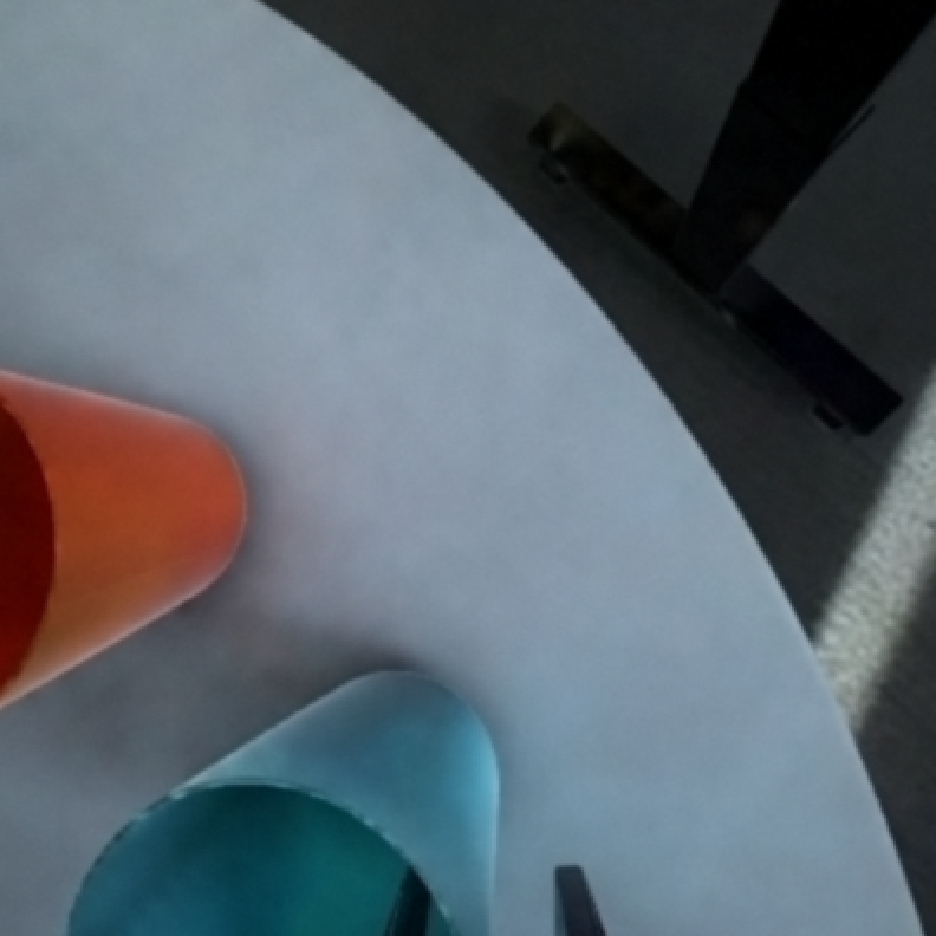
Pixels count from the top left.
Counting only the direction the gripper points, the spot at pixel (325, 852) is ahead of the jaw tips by four centimetres.
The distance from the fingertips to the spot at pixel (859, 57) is forty-one centimetres.
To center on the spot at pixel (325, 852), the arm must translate left.
